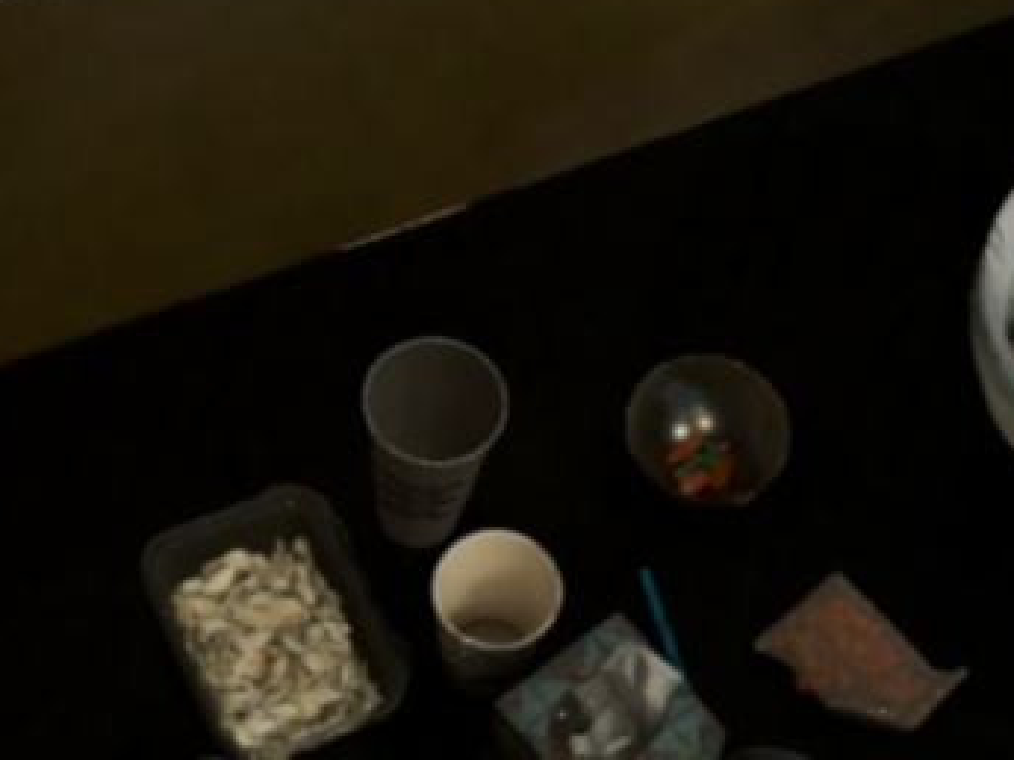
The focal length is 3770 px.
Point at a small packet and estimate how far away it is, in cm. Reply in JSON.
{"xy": [841, 623], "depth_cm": 266.6}
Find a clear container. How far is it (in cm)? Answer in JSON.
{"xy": [257, 522], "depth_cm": 262.8}
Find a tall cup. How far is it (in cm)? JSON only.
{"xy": [417, 384], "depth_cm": 262.0}
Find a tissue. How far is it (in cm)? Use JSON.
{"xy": [632, 673], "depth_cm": 250.3}
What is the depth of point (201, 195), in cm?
266.6
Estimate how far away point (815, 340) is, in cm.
281.5
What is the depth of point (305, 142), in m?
2.669
